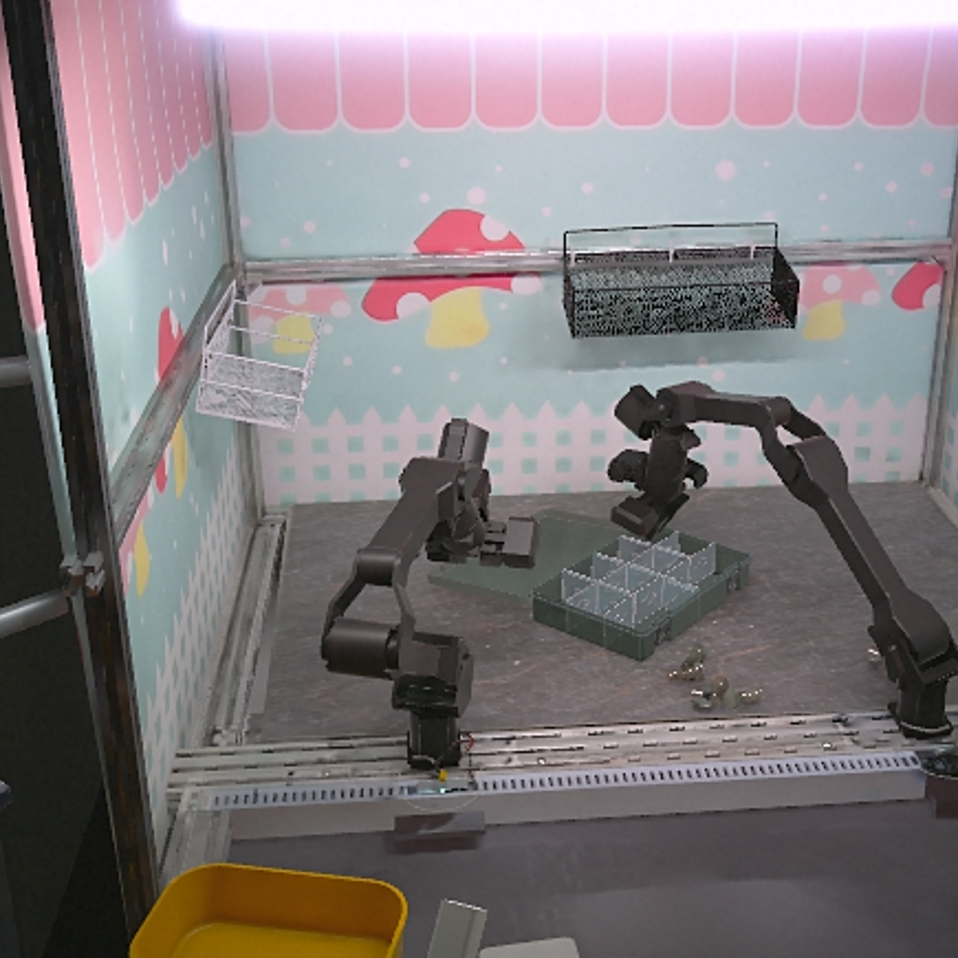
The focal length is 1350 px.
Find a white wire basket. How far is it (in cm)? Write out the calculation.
Position in the image: (210, 368)
Edges: (202, 343), (314, 365)
Apparent span = √((314 - 202)² + (365 - 343)²) = 114 px
Actual span ≈ 15.5 cm
Distance = focal length × actual span / apparent span = 1350 × 15.5 / 114 = 183.6 cm
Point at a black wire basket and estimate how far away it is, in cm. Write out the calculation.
Position in the image: (782, 296)
Edges: (564, 284), (794, 274)
Apparent span = √((794 - 564)² + (284 - 274)²) = 230 px
Actual span ≈ 37.9 cm
Distance = focal length × actual span / apparent span = 1350 × 37.9 / 230 = 222.5 cm
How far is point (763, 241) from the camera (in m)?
2.255
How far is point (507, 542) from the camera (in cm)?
166.9
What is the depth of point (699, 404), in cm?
188.2
